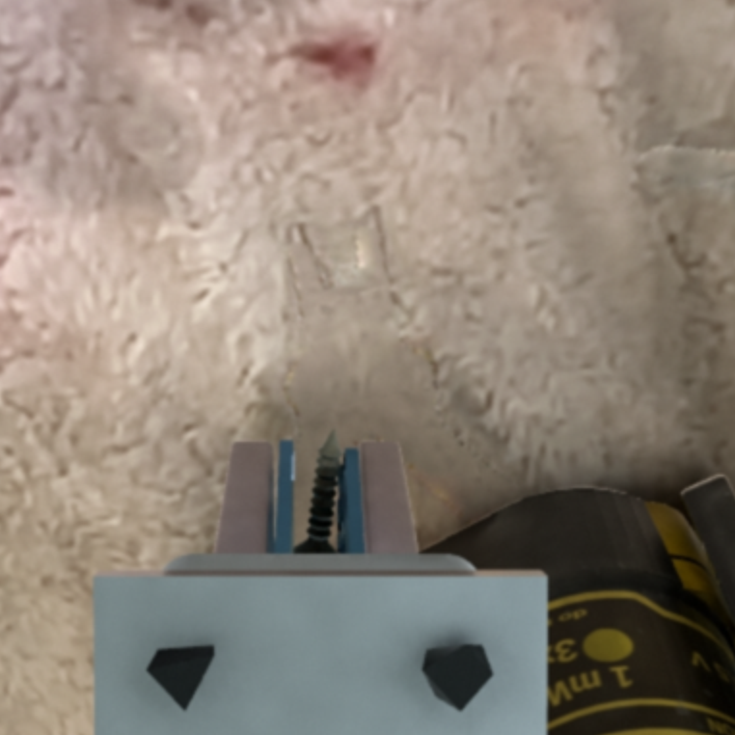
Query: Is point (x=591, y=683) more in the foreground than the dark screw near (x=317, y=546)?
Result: no
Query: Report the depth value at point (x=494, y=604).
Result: The estimated depth of point (x=494, y=604) from the camera is 7.9 cm.
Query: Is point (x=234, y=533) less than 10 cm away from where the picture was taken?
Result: no
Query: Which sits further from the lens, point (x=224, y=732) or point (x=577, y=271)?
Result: Of point (x=577, y=271) and point (x=224, y=732), the camera is farther from point (x=577, y=271).
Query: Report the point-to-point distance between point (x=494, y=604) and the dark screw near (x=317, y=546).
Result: A string stretched from point (x=494, y=604) to the dark screw near (x=317, y=546) would measure 11.8 cm.
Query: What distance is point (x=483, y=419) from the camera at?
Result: From the lens, point (x=483, y=419) is about 27.6 cm away.
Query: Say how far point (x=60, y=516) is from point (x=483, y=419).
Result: From point (x=60, y=516) to point (x=483, y=419) it is 9.2 cm.
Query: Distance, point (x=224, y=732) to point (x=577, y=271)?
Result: Straight-line distance, point (x=224, y=732) to point (x=577, y=271): 19.6 cm.
